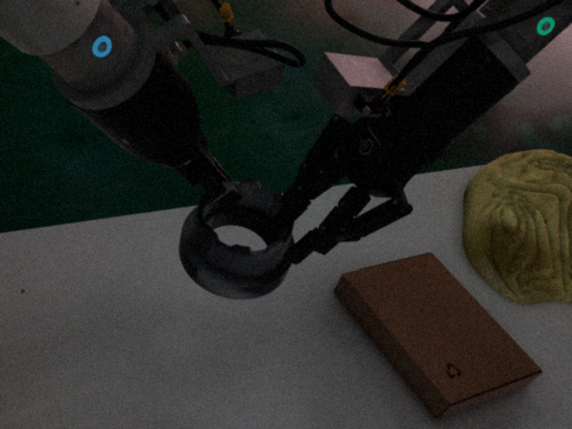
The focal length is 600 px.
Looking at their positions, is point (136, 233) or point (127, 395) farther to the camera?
point (136, 233)

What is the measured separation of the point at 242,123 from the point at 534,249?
1394 millimetres

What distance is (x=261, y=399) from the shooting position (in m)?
0.787

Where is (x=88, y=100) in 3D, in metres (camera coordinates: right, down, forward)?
(-0.129, -0.074, 0.392)

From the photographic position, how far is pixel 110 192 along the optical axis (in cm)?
186.9

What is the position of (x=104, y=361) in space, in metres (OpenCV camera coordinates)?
(-0.233, 0.189, 0.772)

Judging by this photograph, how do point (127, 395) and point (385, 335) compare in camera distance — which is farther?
point (385, 335)

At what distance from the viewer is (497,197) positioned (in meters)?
1.073

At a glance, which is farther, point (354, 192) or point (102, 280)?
point (102, 280)

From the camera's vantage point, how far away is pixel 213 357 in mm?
810

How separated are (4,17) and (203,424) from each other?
1.858 feet

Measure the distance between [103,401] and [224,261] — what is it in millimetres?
300

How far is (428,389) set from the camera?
0.815 metres

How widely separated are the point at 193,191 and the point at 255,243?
3.389 ft

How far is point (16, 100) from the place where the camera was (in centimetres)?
204.1

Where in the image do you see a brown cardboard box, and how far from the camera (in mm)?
(464,357), 843 mm

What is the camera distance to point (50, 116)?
2.028 meters

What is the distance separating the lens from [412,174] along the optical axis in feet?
1.655
